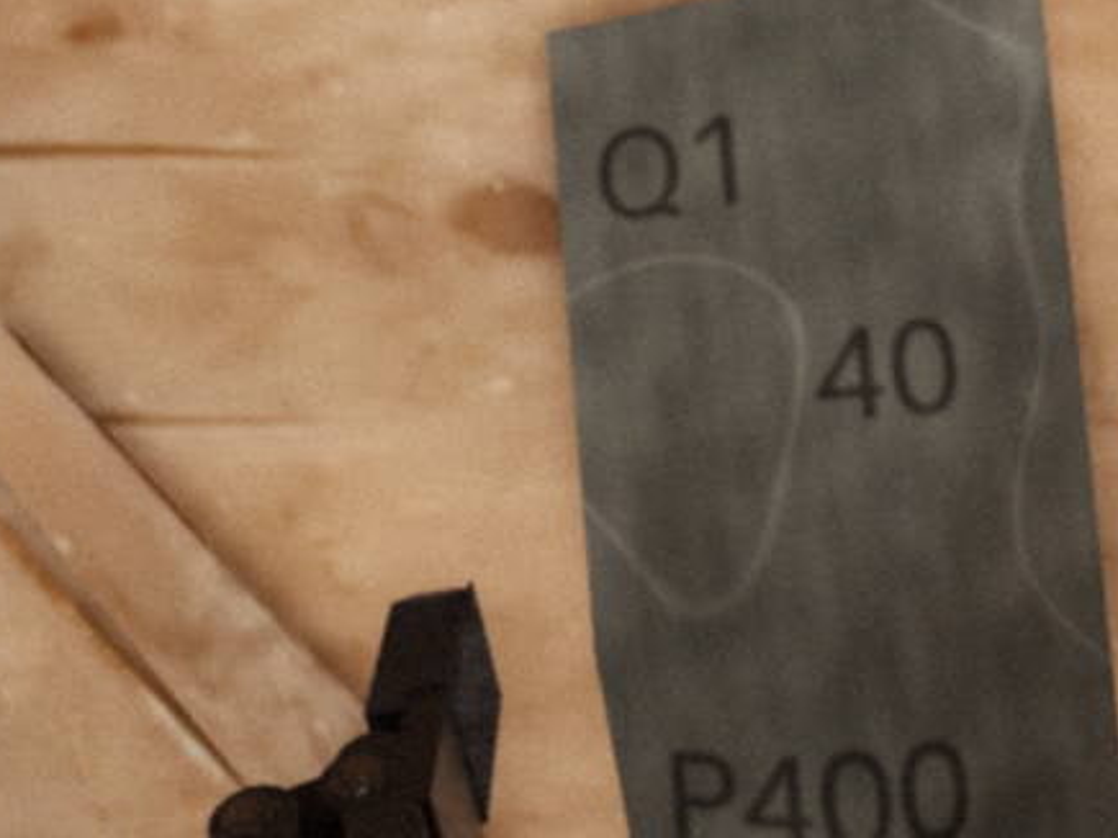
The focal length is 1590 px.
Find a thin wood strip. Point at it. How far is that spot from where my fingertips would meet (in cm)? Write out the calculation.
Where the fingertips would meet: pixel (813, 586), depth ≈ 17.6 cm
Thin wood strip: pixel (47, 425), depth ≈ 20.7 cm
Forward = object depth − fingertip depth = 20.7 − 17.6 = 3.1 cm
Right of the fingertips ≈ -9.8 cm
Down from the fingertips ≈ -1.4 cm
Total distance = √(forward² + right² + down²) = √(3.1² + (-9.8)² + (-1.4)²) = 10.4 cm
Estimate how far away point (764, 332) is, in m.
0.197
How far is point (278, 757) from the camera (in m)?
0.201
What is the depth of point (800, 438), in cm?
19.5
